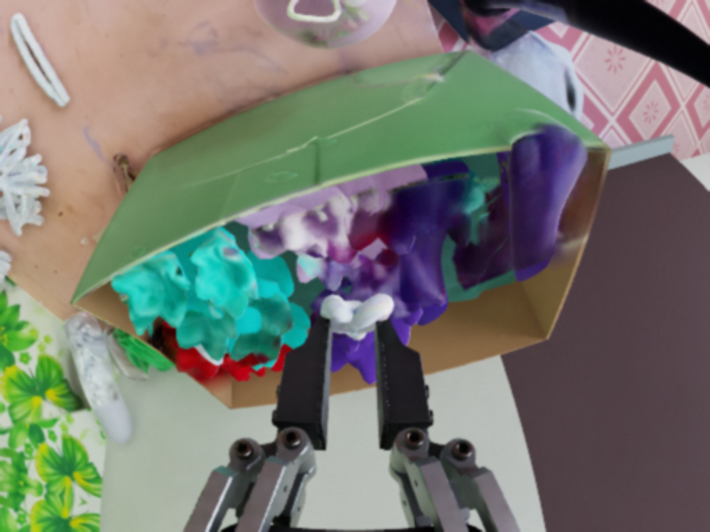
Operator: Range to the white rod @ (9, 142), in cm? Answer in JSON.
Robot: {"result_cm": 15.2}
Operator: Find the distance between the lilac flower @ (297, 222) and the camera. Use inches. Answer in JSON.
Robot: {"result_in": 5.1}
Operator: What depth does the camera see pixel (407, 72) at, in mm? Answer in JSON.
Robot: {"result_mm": 166}
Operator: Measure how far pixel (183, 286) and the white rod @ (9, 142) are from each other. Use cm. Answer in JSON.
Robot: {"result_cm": 25.1}
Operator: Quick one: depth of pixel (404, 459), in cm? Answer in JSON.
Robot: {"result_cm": 7.6}
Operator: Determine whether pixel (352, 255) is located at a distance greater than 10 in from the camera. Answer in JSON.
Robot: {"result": false}
